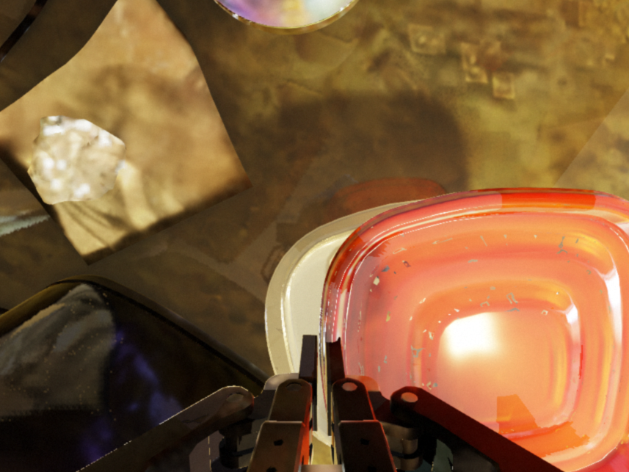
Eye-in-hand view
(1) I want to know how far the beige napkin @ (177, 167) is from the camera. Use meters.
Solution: 0.285
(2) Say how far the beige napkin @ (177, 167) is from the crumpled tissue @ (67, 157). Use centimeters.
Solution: 7.1
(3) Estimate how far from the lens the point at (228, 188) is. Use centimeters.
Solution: 28.7
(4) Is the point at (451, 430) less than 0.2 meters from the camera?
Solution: yes
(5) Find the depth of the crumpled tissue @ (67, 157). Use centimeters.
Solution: 25.7
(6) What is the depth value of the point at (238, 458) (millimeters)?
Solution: 116
